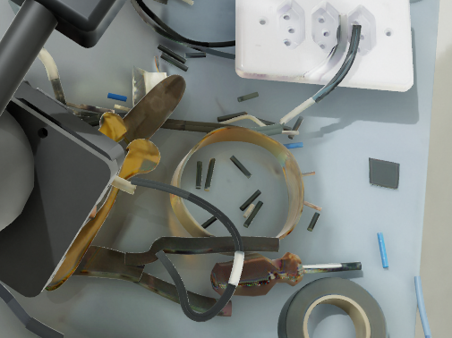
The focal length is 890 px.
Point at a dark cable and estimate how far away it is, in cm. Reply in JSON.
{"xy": [18, 309], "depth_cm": 53.7}
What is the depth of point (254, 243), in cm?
54.1
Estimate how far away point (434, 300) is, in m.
1.05
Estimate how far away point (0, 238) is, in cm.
34.9
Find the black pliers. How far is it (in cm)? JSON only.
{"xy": [112, 261], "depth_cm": 54.5}
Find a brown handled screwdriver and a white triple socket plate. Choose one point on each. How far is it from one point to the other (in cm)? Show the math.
Brown handled screwdriver: pixel (254, 265), depth ≈ 54.0 cm
White triple socket plate: pixel (273, 39), depth ≈ 56.9 cm
Difference across the image ≈ 14.4 cm
Depth difference = 56.9 - 54.0 = 2.9 cm
Straight-line distance = sqrt(difference across the image^2 + depth difference^2) = sqrt(14.4^2 + 2.9^2) = 14.7 cm
